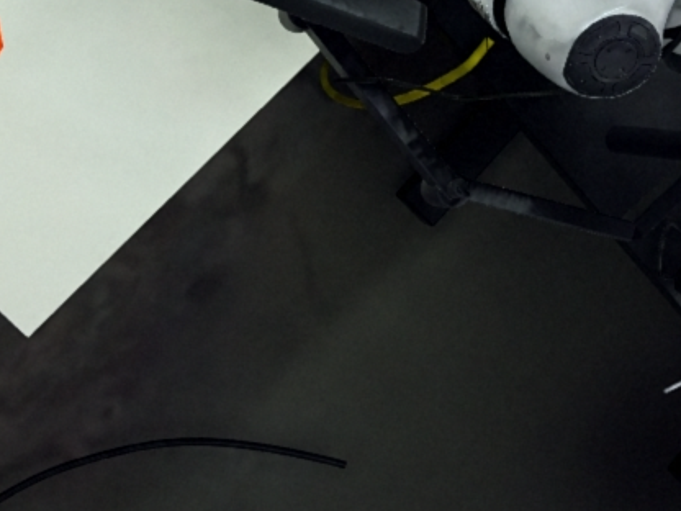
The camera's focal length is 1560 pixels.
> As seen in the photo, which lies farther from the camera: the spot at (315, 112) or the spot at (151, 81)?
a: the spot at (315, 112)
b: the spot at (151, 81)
a
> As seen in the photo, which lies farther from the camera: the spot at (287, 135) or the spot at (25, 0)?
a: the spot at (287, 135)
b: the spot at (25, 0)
a
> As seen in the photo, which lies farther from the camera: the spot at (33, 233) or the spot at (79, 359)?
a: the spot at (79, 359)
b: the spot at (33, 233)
a
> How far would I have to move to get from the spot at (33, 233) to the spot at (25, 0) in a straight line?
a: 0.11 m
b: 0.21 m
b
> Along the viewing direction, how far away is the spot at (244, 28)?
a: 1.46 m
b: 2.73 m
a
